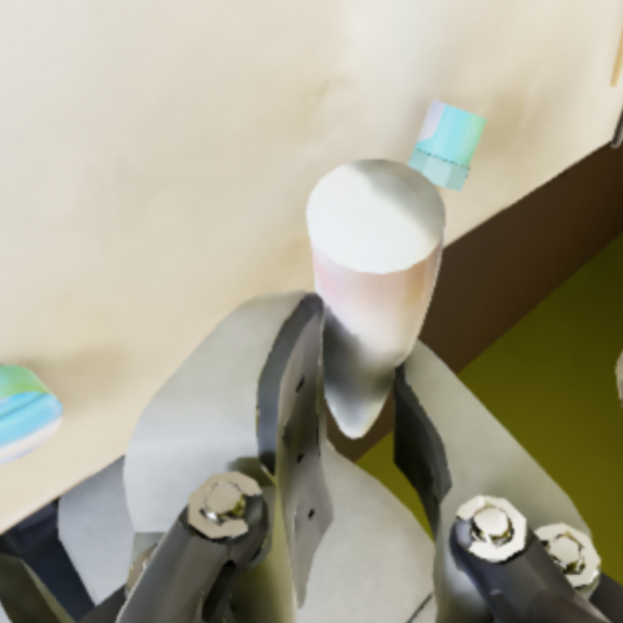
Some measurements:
Checking the small jar at (444, 146) against the tapered tube at (376, 248), the one with less depth is the tapered tube.
The actual distance between the small jar at (444, 146) and the tapered tube at (376, 248) is close to 20.8 centimetres.
From where the picture was taken, the point at (355, 361) is about 10.5 centimetres away.
